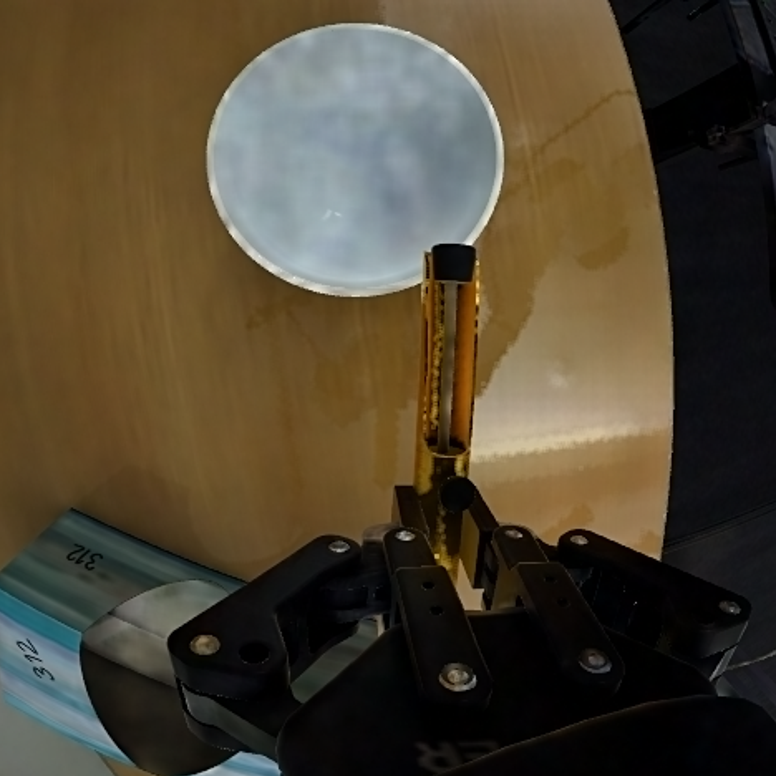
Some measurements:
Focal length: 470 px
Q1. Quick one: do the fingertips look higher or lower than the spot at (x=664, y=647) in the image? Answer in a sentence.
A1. The fingertips are higher in the image.

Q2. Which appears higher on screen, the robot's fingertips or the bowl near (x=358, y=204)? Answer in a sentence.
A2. In the image, the bowl near (x=358, y=204) appears higher than the robot's fingertips.

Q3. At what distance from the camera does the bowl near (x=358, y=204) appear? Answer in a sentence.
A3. The camera is 0.237 meters from the bowl.

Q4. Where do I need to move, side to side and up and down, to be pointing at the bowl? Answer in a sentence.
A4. Move 0.026 meters to the left and 0.127 meters up.

